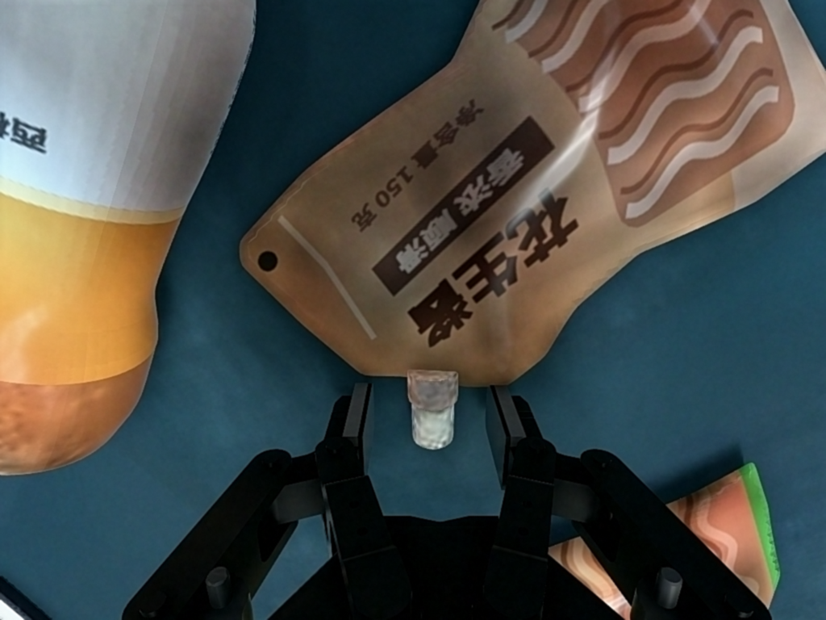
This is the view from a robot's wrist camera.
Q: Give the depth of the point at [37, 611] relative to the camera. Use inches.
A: 9.9 inches
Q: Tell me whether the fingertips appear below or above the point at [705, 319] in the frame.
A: below
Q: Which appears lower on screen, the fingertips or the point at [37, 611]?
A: the point at [37, 611]
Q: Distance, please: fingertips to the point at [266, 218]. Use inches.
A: 3.7 inches
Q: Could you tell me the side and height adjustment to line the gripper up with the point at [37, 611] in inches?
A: 7.9 inches left, 5.1 inches down
